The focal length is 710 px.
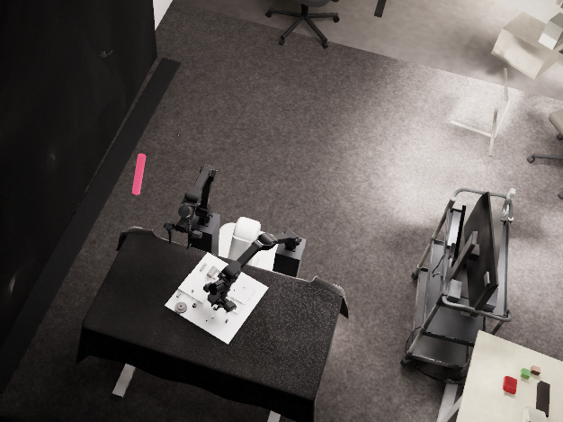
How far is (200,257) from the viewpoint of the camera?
377.7cm

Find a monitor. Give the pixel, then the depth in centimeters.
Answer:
(476, 240), 353.6 centimeters

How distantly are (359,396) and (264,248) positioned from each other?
1.309 meters

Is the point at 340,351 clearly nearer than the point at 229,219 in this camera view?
Yes

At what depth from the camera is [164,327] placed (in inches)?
138.69

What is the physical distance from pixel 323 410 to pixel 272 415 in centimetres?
30.5

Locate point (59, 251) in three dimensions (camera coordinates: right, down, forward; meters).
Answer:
(-1.436, 0.262, 4.595)

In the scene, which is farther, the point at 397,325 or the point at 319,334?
the point at 397,325

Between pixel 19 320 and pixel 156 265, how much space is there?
3.779 feet

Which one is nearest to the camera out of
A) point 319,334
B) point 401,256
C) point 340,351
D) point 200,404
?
point 319,334

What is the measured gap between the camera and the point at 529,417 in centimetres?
339.0

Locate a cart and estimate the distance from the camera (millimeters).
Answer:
[444, 332], 4043 millimeters

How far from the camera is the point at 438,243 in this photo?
4374 mm

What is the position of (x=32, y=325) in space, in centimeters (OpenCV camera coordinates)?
(-150.2, 69.0, 428.3)

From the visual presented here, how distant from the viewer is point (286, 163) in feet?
17.161

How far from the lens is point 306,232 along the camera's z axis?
4.891 meters

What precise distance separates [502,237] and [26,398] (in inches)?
112.85

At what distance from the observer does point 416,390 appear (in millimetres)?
4303

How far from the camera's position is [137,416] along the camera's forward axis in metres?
4.047
